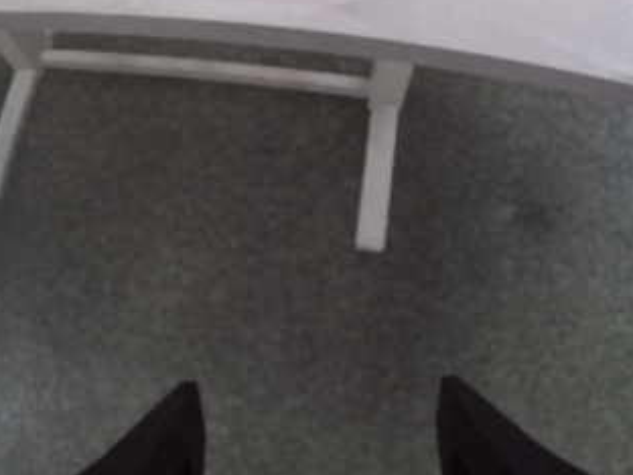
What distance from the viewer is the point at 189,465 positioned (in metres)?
0.097

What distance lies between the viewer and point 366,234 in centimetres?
82.0

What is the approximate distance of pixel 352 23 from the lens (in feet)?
0.860

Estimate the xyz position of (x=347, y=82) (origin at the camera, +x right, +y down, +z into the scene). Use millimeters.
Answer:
(47, -234, 873)

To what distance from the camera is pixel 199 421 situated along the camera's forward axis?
107mm

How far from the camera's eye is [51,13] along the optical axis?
267 millimetres

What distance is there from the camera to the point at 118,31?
0.280 metres

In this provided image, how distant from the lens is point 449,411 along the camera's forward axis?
0.328ft

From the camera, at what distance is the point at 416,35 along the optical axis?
26.1cm

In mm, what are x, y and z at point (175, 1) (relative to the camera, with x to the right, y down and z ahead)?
(-69, -113, 266)

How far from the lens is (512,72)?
269 millimetres
